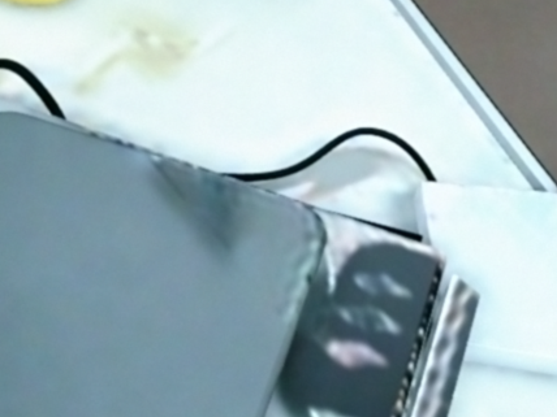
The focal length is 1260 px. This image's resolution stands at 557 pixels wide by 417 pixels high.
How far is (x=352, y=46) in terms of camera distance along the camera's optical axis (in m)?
0.514

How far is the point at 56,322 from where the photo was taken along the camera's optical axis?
0.350m

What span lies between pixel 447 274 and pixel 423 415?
0.075 metres

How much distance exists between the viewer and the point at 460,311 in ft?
1.283

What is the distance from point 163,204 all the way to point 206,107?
101 mm

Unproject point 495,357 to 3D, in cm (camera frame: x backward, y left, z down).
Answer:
(-41.6, -7.1, 4.9)

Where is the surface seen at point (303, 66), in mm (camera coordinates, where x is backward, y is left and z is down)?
(-501, -10, -57)

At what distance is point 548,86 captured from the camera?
51.5 cm

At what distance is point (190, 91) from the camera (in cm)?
48.1

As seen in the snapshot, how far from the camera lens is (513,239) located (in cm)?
44.2

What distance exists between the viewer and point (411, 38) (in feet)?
1.717

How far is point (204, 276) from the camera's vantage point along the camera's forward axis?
369 mm
